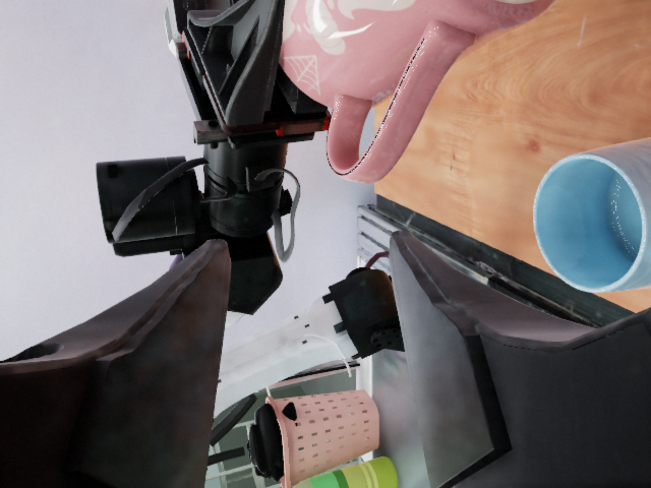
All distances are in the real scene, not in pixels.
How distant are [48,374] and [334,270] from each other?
0.862m

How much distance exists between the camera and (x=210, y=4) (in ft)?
1.182

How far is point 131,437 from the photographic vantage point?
8.1 centimetres

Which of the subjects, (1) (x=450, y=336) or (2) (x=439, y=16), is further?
(2) (x=439, y=16)

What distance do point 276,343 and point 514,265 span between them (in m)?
0.269

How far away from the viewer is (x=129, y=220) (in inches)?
13.00

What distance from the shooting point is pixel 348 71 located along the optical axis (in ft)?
0.740

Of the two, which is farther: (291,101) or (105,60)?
(105,60)

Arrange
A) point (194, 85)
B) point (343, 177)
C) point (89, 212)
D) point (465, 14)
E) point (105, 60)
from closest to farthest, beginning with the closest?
point (465, 14) → point (343, 177) → point (194, 85) → point (105, 60) → point (89, 212)

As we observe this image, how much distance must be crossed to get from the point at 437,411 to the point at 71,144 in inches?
29.03

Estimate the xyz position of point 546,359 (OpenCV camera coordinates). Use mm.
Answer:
(23, 12, 54)

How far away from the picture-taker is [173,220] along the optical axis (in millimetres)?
350

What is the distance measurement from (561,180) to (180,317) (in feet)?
1.093

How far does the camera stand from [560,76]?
0.441m

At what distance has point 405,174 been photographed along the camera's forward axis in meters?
0.721

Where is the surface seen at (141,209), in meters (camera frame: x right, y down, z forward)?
(-0.121, -0.022, 0.339)

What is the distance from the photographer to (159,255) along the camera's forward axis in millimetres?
804
